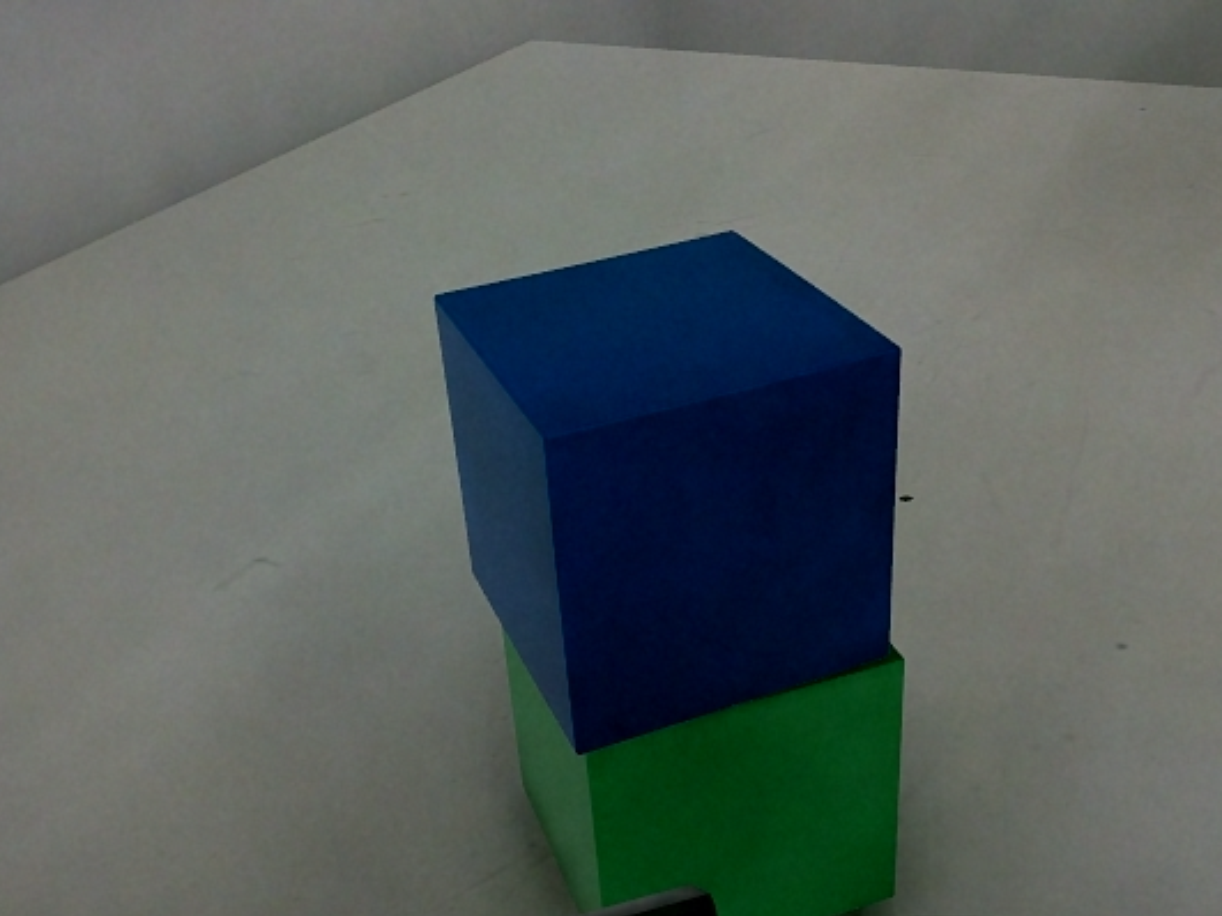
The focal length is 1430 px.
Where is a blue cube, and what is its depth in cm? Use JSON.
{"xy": [696, 376], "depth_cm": 18.2}
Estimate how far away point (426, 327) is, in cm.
44.7
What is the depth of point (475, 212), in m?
0.536
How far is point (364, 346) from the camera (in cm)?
43.8
